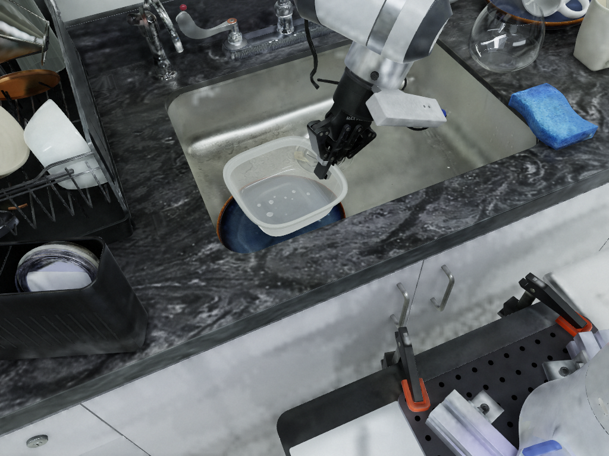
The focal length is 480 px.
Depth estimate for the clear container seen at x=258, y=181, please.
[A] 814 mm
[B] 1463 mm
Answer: [A] 814 mm
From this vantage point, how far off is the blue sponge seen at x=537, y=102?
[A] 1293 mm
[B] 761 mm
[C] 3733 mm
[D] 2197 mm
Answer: [B] 761 mm
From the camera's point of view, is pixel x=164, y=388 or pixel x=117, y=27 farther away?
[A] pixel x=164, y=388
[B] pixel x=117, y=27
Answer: [B] pixel x=117, y=27
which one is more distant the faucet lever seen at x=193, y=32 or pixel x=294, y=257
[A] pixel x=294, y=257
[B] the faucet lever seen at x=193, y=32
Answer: [B] the faucet lever seen at x=193, y=32
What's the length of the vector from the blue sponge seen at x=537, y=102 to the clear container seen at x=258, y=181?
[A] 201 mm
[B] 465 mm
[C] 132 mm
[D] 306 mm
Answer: [B] 465 mm
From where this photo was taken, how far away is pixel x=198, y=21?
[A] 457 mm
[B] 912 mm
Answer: [B] 912 mm
